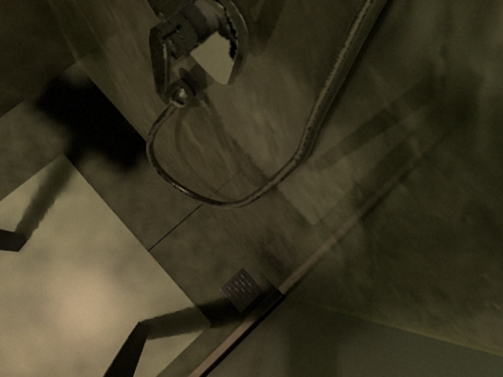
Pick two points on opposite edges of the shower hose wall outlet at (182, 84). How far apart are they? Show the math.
True span ≈ 5.5 cm
Edges: (178, 69), (188, 102)
Span in pixels = sqrt((188 - 178)^2 + (102 - 69)^2) = 34 px
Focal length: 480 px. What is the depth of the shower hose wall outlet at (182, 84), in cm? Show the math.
Depth = focal length * true span / span in pixels = 480 * 5.5 / 34 = 77.6 cm
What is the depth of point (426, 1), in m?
0.278
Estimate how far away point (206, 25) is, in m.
0.516
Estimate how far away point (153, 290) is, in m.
1.490
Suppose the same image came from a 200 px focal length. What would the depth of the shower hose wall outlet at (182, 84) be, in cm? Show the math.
Depth = focal length * true span / span in pixels = 200 * 5.5 / 34 = 32.4 cm
